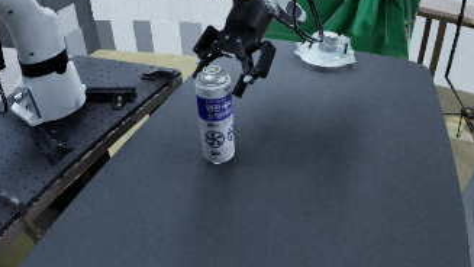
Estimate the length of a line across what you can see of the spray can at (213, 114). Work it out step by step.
True span ≈ 5.7 cm
Edge pixels: (198, 116), (231, 112)
Span in pixels = √((231 - 198)² + (116 - 112)²) = 33 px
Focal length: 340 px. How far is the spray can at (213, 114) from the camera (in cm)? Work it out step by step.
Depth = focal length · true span / span in pixels = 340 · 5.7 / 33 = 58.7 cm
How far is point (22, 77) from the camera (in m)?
0.648
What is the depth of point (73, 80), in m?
0.699
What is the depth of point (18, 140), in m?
0.683
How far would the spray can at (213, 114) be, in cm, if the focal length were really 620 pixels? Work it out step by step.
Depth = focal length · true span / span in pixels = 620 · 5.7 / 33 = 107.1 cm
